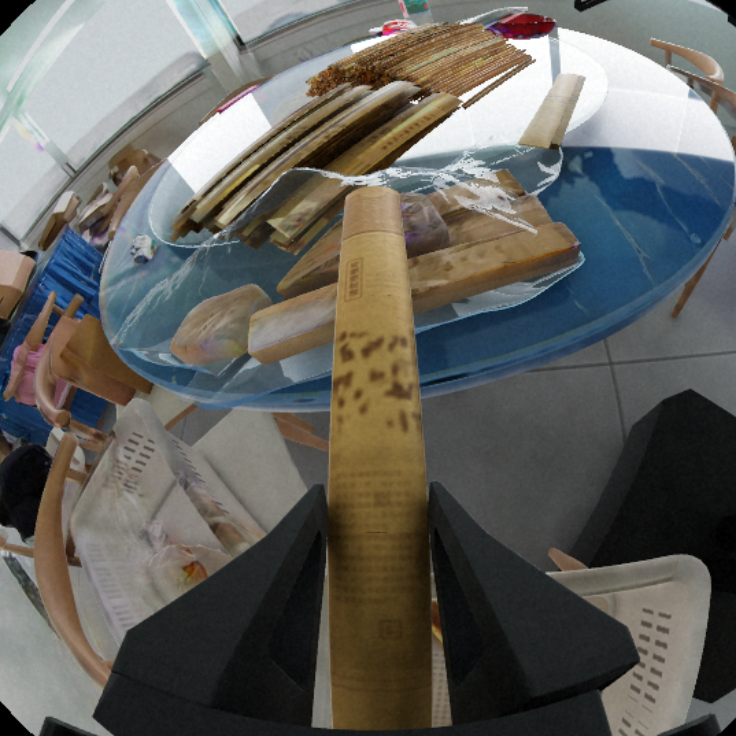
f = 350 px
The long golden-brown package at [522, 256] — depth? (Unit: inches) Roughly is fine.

8 in

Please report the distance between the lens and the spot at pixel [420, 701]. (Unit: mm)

71 mm

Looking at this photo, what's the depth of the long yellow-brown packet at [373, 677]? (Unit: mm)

75 mm

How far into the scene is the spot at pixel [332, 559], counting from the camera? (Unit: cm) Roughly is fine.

10 cm

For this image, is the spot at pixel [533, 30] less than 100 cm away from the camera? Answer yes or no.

Yes

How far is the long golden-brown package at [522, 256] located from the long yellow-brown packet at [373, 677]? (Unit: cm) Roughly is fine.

25 cm

